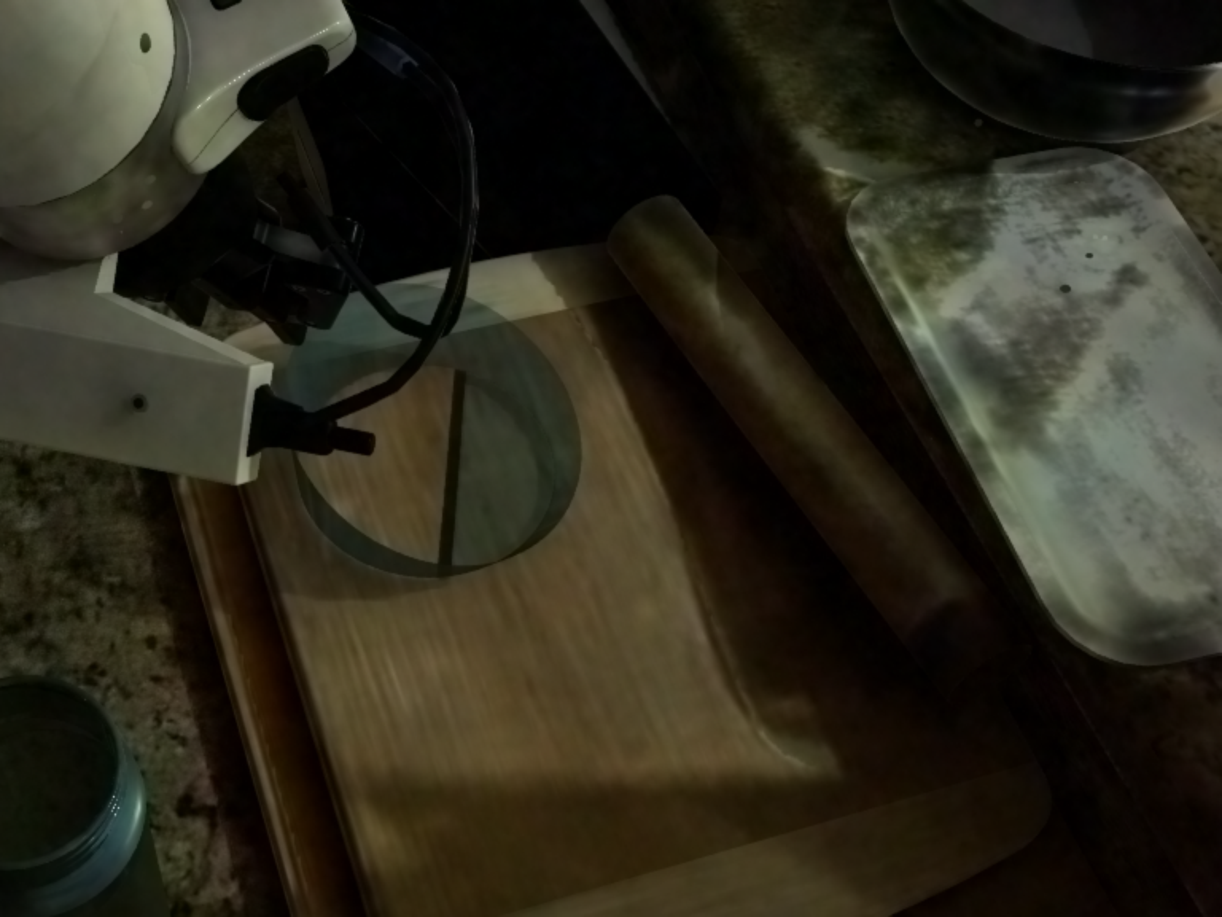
Could you tell me whether the long brown cylinder would fit into a gap 60 mm wide? yes
Please tell me how long the long brown cylinder is. Report lengths in mm. Number only. 277
Is the clear bottle or is the long brown cylinder the farther one from the camera? long brown cylinder
Tell me the distance from the viewpoint to the translucent bowl at (502, 479). Report lengths in mm. Number only. 771
The translucent bowl at (502, 479) to the long brown cylinder at (893, 526), how far in mm? Number only. 174
